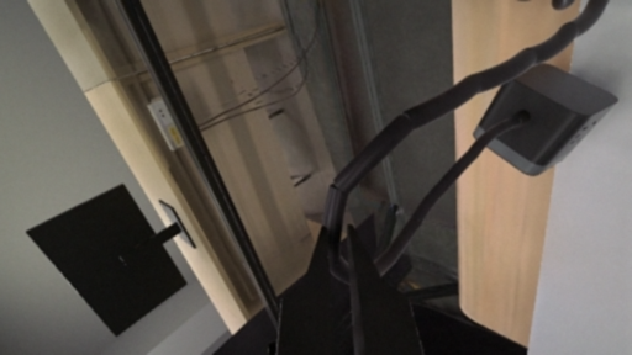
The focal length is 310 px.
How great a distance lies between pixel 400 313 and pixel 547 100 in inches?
8.16

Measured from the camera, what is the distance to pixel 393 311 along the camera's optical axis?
2.98 inches

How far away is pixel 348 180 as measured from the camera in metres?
0.101

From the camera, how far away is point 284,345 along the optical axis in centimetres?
6.9

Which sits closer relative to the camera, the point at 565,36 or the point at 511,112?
the point at 565,36

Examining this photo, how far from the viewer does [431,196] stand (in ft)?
0.601

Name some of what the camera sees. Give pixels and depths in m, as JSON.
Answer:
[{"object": "black power cord", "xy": [431, 110], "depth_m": 0.100}]

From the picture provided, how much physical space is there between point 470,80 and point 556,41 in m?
0.047

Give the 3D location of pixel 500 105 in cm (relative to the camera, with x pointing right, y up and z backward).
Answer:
(13.9, 5.4, -23.5)

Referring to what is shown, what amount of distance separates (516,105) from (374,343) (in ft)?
0.733

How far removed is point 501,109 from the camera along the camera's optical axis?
0.772 ft

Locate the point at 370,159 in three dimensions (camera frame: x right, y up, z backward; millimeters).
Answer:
(17, 6, -99)

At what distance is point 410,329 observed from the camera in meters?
0.072

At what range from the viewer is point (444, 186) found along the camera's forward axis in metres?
0.185

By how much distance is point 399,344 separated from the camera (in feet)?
0.227

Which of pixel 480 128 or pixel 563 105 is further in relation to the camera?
pixel 480 128

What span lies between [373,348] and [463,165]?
15.0 centimetres
